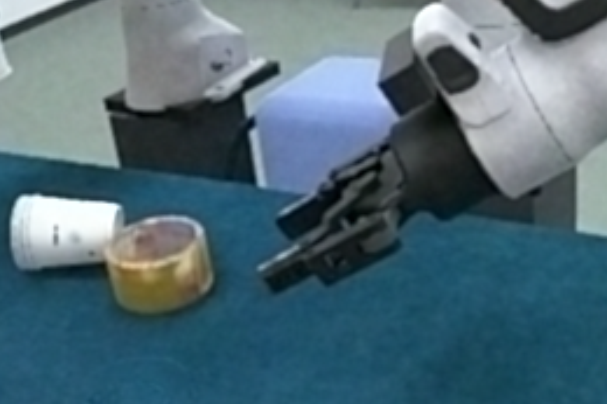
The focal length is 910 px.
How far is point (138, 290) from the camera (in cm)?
75.9
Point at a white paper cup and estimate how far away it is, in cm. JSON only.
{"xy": [52, 237], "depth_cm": 82.1}
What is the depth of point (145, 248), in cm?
83.0
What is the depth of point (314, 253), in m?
0.555
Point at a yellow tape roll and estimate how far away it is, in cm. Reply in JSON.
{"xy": [178, 267], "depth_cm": 75.9}
